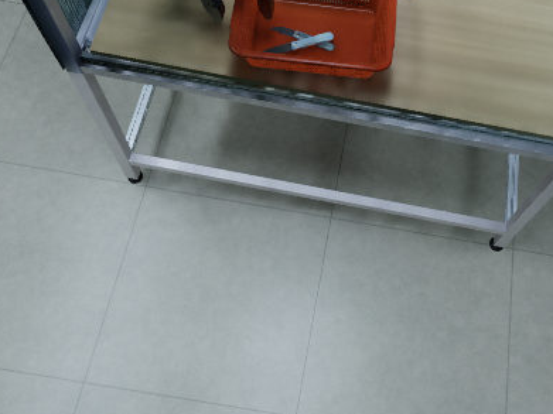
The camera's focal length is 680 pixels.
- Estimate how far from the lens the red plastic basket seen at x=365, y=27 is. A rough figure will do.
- 1.6 m
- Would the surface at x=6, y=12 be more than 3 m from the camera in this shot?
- Nope
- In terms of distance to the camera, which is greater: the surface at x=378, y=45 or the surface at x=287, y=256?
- The surface at x=287, y=256
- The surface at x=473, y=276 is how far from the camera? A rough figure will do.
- 2.1 m
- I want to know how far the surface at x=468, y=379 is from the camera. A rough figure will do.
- 2.0 m
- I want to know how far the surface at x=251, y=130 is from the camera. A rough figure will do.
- 2.3 m
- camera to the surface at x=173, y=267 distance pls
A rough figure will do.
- 2.1 m
